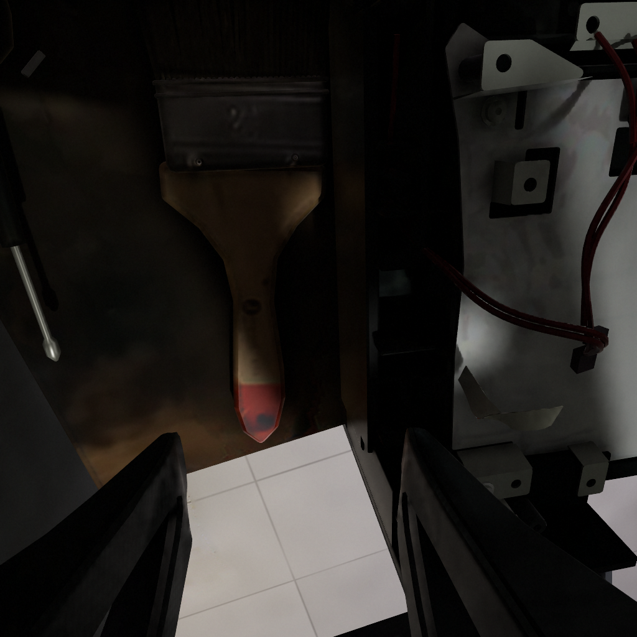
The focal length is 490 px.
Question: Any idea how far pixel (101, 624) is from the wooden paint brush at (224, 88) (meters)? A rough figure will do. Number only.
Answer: 0.28

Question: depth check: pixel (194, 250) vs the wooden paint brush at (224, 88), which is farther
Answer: pixel (194, 250)

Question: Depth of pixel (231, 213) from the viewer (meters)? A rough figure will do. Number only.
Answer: 0.19

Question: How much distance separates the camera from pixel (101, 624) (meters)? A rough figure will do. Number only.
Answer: 0.27

